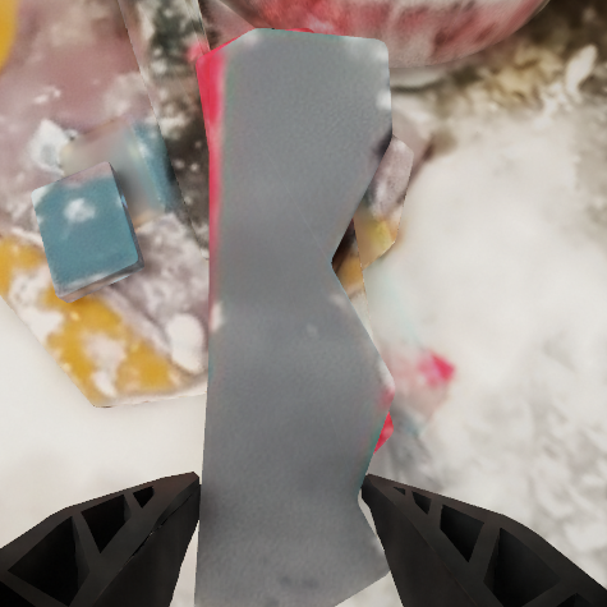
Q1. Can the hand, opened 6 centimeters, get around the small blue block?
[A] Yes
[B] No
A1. [A] Yes

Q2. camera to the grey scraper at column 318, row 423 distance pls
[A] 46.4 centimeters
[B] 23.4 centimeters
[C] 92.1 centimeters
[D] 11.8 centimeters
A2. [D] 11.8 centimeters

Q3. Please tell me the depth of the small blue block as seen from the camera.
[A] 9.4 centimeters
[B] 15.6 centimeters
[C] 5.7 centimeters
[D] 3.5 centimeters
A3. [B] 15.6 centimeters

